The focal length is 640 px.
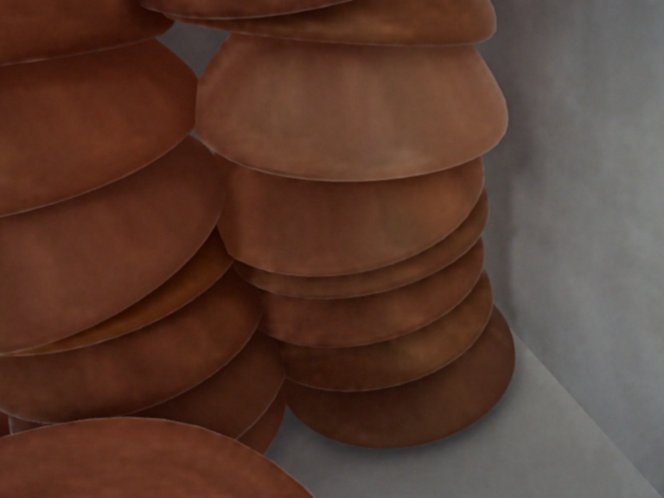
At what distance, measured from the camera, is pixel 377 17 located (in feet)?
0.33

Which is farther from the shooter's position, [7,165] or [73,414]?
[73,414]

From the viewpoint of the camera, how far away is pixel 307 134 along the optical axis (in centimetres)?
10.7

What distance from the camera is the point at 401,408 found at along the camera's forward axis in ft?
0.49

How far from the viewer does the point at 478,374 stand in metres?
0.15

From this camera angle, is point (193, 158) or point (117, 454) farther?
point (193, 158)

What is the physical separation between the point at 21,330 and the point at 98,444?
23 millimetres

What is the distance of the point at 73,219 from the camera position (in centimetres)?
10.9

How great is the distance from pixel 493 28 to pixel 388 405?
0.09 metres

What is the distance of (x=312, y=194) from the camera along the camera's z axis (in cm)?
12.2

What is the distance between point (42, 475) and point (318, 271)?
0.189ft

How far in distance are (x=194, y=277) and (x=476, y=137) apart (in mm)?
60

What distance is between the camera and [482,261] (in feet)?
0.50

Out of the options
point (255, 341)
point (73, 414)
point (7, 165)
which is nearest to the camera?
point (7, 165)

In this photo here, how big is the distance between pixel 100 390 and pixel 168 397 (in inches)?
0.49

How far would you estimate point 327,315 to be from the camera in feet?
0.45

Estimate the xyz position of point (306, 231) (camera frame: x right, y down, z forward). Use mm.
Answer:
(-5, -3, 123)

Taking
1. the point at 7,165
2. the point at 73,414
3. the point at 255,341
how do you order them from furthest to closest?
the point at 255,341
the point at 73,414
the point at 7,165

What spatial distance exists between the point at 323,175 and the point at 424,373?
0.192ft

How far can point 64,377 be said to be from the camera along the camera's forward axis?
12.2 cm

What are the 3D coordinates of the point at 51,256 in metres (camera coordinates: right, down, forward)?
(-0.046, 0.001, 0.107)

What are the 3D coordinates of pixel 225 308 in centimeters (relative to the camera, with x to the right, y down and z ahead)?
(-2.2, 1.2, 13.5)
